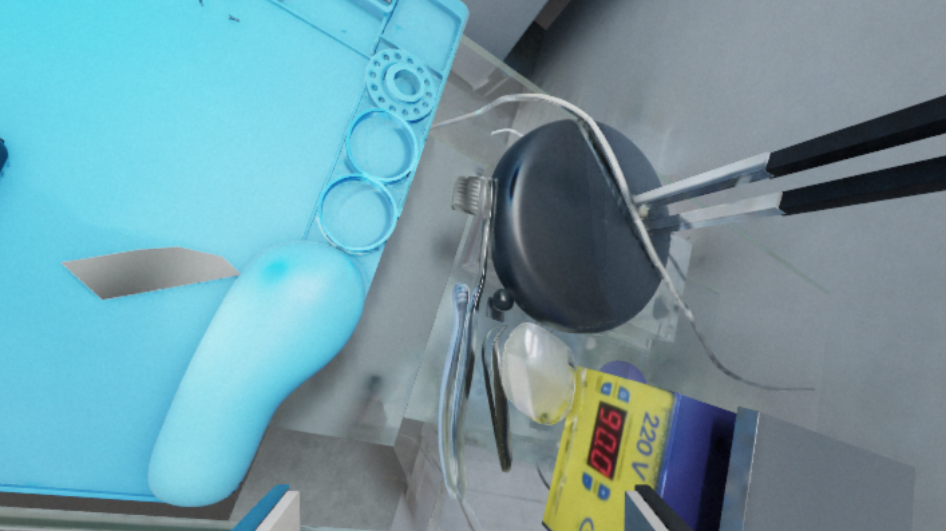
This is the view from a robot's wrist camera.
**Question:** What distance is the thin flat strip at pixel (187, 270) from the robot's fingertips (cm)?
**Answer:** I'd put it at 15.0 centimeters.

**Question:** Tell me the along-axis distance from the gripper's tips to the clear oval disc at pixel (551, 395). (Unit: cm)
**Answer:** The clear oval disc is 11.4 centimeters ahead.

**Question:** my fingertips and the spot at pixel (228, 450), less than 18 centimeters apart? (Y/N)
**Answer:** Y

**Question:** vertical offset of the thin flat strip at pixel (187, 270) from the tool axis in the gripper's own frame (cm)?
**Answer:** Move 7.0 centimeters up.

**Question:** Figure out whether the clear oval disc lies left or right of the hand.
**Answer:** Going by the photo, right.

